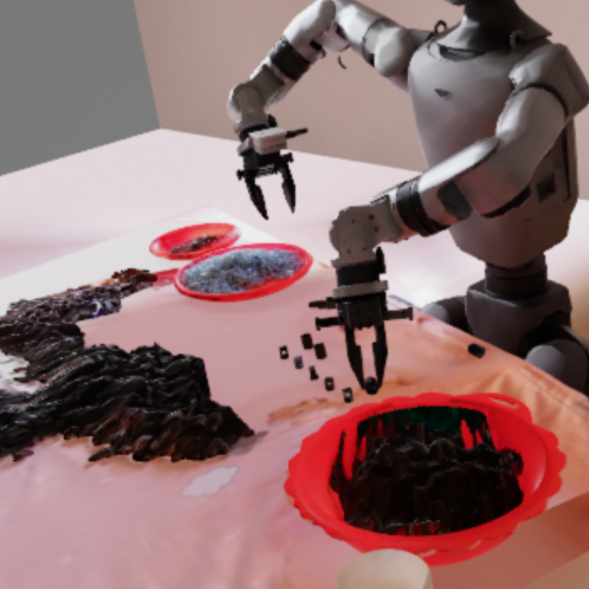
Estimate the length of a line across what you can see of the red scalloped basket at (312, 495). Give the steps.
Real size ≈ 24.9 cm
Edges: (287, 479), (562, 479)
Size in the image = 562 - 287 = 275 px
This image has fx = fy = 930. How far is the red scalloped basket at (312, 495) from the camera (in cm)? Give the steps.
Distance = focal length × real size / size in the image = 930 × 24.9 / 275 = 84.2 cm
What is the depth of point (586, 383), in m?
1.237
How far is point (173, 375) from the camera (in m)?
1.172
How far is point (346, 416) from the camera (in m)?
0.963
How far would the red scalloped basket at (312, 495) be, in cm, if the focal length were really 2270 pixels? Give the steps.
Distance = focal length × real size / size in the image = 2270 × 24.9 / 275 = 205.5 cm
